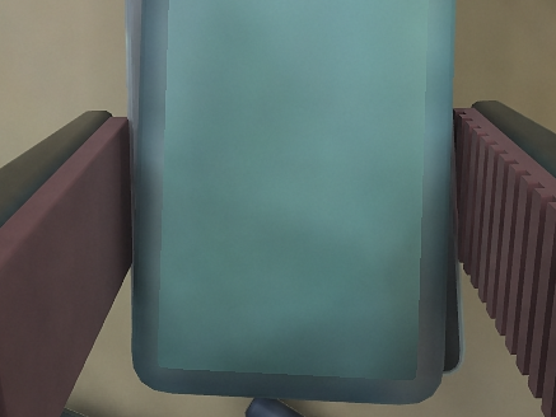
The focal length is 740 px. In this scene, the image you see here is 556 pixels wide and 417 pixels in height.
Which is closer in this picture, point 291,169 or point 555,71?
point 291,169

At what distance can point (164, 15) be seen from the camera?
3.74 inches

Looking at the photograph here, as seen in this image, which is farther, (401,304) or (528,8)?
(528,8)

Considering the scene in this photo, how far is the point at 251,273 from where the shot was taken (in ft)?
0.313

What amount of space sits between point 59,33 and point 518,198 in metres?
0.159

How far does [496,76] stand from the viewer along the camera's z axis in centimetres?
20.2

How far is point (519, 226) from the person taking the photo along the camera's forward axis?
7.6 centimetres

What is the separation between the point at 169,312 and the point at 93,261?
0.016 meters

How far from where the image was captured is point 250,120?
0.312ft

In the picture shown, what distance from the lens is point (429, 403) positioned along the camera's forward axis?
20.5 centimetres

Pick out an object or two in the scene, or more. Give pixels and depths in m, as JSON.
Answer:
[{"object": "green whiteboard eraser", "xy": [349, 263], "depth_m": 0.095}]

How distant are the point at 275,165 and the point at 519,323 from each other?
0.036 meters

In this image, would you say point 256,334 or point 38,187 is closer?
point 38,187

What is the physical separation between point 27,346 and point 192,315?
0.035 metres

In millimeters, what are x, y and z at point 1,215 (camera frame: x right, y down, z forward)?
(-25, 1, 66)

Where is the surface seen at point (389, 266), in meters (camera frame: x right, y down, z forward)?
(0.014, 0.007, 0.095)

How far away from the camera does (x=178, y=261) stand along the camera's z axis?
0.096 metres

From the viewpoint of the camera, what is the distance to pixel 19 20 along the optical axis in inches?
7.98
